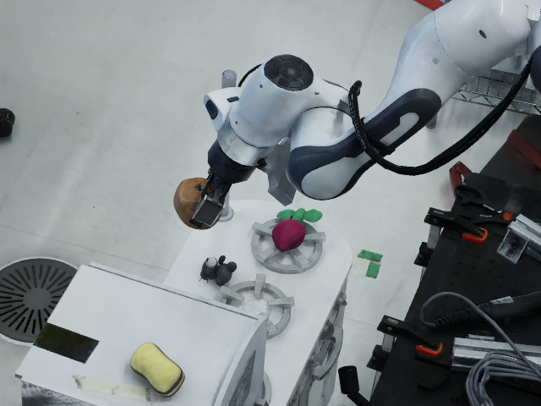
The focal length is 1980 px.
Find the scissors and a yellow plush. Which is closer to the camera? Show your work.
Scissors: at (490, 219), depth: about 337.9 cm
Yellow plush: at (165, 369), depth: about 291.0 cm
Depths: 291.0 < 337.9
Closer: yellow plush
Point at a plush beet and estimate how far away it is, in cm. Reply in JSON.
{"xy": [292, 235], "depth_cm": 360.8}
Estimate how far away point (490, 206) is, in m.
3.400
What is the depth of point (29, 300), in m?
4.121
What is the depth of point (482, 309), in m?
3.202
